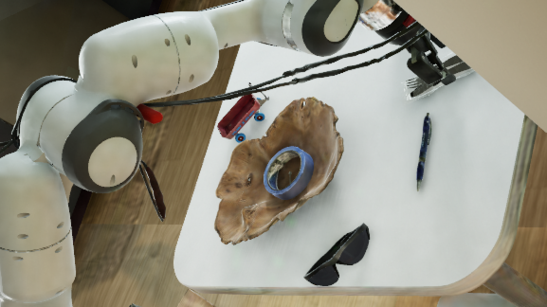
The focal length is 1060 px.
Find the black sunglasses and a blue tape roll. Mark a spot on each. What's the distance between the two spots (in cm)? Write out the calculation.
Black sunglasses: pixel (355, 248), depth ≈ 168.8 cm
Blue tape roll: pixel (304, 160), depth ≈ 185.4 cm
Difference in the image plane ≈ 15.8 cm
Depth difference = 185.4 - 168.8 = 16.6 cm
Distance = √(difference in the image plane² + depth difference²) = √(15.8² + 16.6²) = 22.9 cm
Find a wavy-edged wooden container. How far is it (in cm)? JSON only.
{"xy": [248, 220], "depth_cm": 188.1}
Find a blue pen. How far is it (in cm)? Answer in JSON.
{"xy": [419, 175], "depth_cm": 167.7}
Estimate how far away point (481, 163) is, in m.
1.609
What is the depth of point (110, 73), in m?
1.343
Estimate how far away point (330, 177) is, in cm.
176.6
